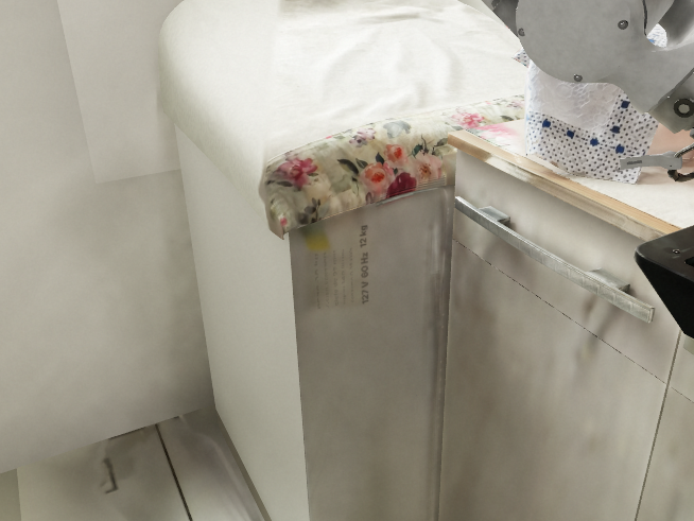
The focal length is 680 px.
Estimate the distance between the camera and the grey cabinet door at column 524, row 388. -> 0.85 m
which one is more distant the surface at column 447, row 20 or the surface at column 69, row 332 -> the surface at column 69, row 332
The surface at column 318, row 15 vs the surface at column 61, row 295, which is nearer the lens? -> the surface at column 318, row 15
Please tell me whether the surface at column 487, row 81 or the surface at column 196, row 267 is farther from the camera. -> the surface at column 196, row 267
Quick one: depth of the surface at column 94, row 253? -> 1.48 m
